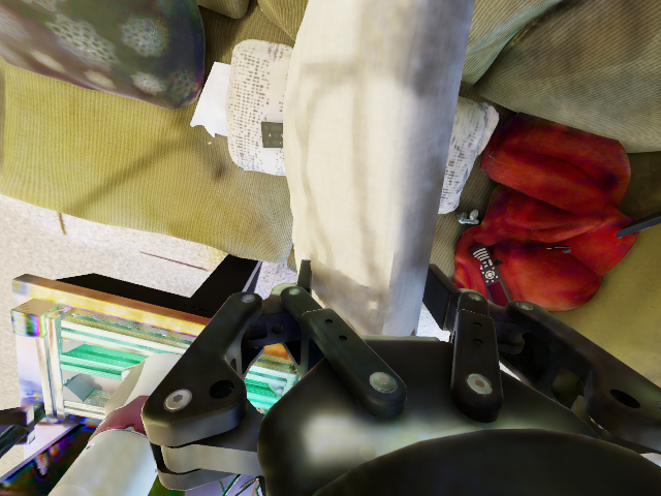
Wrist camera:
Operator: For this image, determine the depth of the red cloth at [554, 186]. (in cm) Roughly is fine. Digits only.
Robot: 66
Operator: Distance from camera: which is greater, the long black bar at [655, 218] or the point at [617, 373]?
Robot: long black bar at [655, 218]
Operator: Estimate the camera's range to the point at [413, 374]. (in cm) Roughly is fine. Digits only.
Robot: 8
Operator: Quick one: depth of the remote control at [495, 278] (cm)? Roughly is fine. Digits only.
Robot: 81
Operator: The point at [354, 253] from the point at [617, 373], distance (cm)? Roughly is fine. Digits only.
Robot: 9
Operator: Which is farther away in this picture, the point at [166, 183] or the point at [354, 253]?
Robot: point at [166, 183]
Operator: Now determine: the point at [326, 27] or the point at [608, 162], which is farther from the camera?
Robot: point at [608, 162]
